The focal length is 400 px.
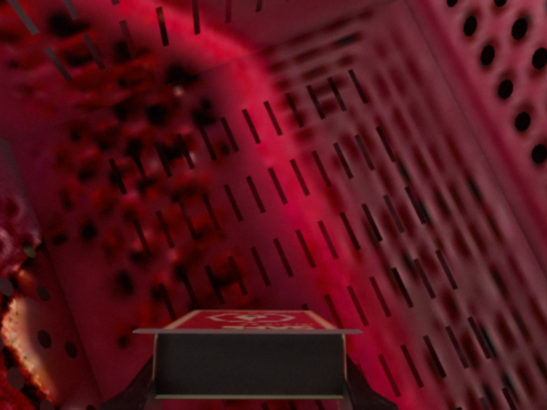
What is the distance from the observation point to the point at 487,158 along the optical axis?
0.845 ft

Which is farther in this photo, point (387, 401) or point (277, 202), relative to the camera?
point (277, 202)

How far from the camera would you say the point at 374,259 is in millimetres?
243

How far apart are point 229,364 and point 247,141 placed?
15.9cm

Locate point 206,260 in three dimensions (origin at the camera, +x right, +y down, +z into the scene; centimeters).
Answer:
(-4.1, 3.4, 23.9)

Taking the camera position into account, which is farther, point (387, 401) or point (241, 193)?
point (241, 193)

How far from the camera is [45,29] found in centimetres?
20.1

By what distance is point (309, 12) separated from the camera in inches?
10.16

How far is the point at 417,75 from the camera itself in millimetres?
266

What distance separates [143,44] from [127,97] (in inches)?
1.54

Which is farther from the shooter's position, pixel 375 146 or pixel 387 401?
pixel 375 146

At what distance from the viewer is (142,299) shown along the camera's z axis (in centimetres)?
23.3

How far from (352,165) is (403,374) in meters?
0.13

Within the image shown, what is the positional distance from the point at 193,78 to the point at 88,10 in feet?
0.24

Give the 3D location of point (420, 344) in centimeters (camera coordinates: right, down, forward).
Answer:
(8.6, 8.2, 23.6)

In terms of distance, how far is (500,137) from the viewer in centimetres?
25.1

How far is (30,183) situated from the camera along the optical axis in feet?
0.80
